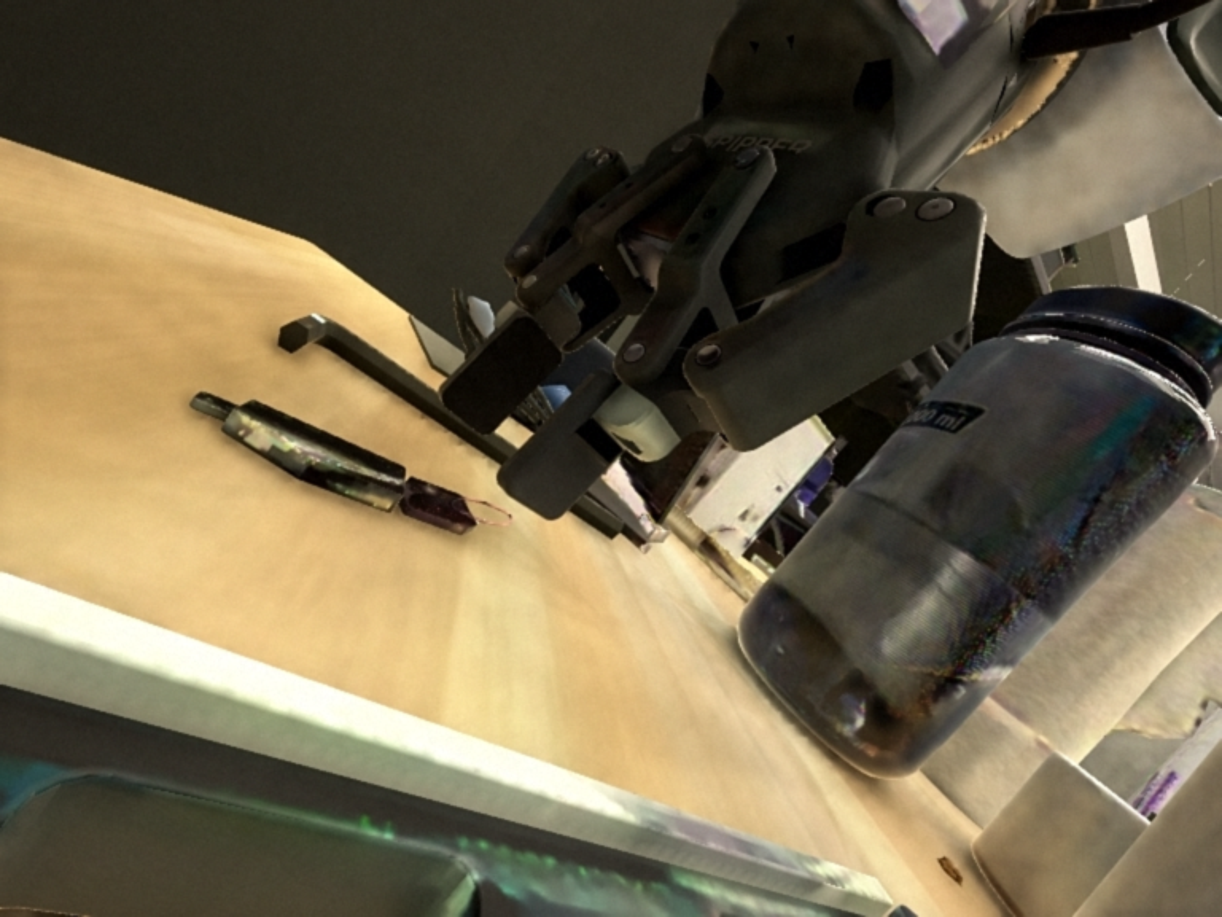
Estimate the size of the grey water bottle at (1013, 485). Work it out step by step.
Physical span: about 18.5 cm
Endpoints: (794, 714), (1143, 350)
Span in the image = sqrt((1143 - 794)^2 + (714 - 350)^2) = 504 px
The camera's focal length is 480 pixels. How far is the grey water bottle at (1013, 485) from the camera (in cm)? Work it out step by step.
Depth = focal length * physical span / span in the image = 480 * 18.5 / 504 = 17.6 cm
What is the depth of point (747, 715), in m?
0.164
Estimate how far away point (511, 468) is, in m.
0.111
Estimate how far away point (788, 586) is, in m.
0.214
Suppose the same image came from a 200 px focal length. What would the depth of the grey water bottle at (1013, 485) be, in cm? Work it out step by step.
Depth = focal length * physical span / span in the image = 200 * 18.5 / 504 = 7.3 cm
